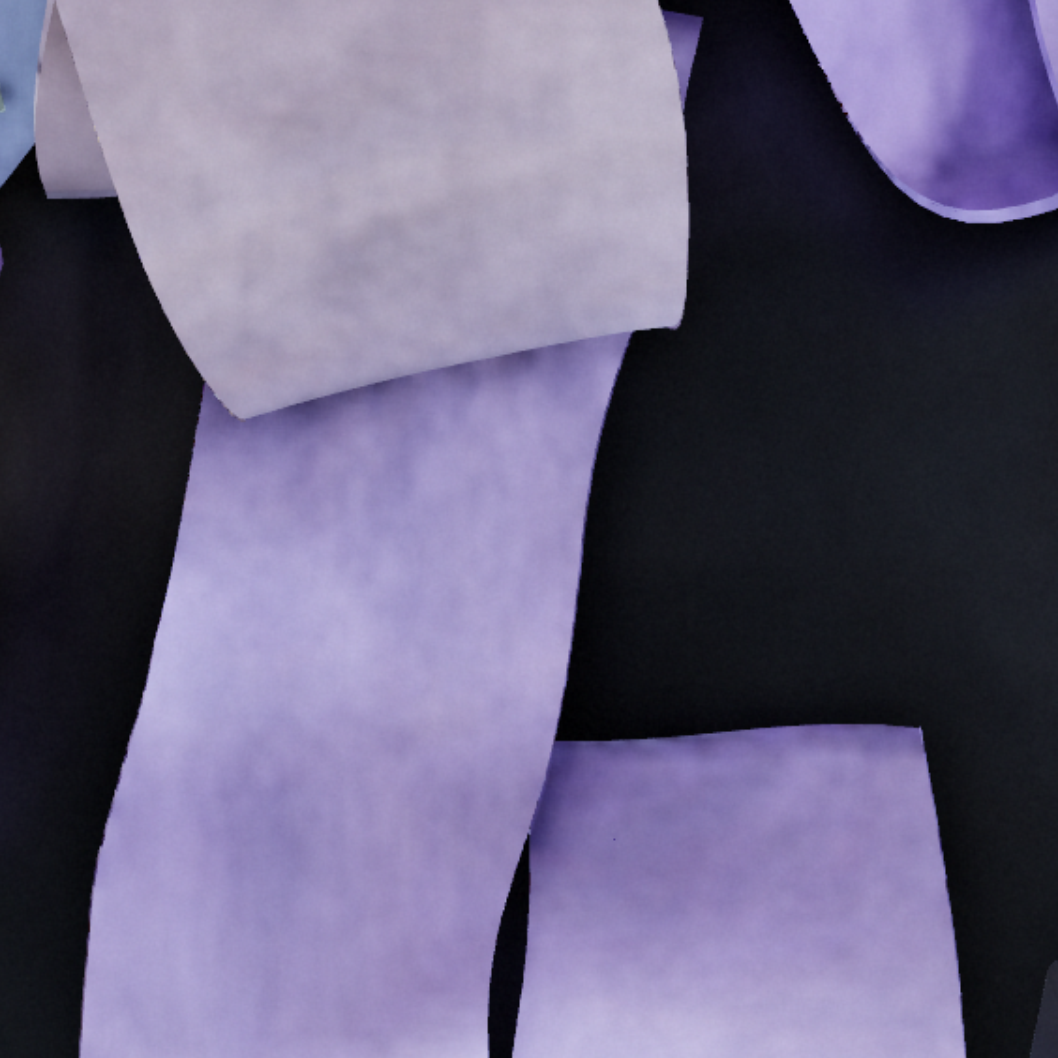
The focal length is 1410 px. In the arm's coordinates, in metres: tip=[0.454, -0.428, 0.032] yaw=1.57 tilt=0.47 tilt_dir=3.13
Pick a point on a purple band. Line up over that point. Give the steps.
Purple band: pixel (349, 734)
Spot straight below the gripper: (489, 911)
Error right in the image ≈ -0.014 m
Error up in the image ≈ 0.022 m
Image right, in the arm's axes = (cos(yaw), sin(yaw)) = (cos(1.57), sin(1.57)) = (0.001, 1.000)
Image up, in the arm's axes = (-sin(yaw), cos(yaw)) = (-1.000, 0.001)
Move = error right × image right + error up × image up = -0.014 × (0.001, 1.000) + 0.022 × (-1.000, 0.001) = (-0.022, -0.014) m
Goal = tip + move = (0.454, -0.428) + (-0.022, -0.014) = (0.432, -0.442) m
Length of the move = √((-0.022)² + (-0.014)²) = 0.026 m
Lined up already (within 0.02 m)? 0.026 ≥ 0.02, so no
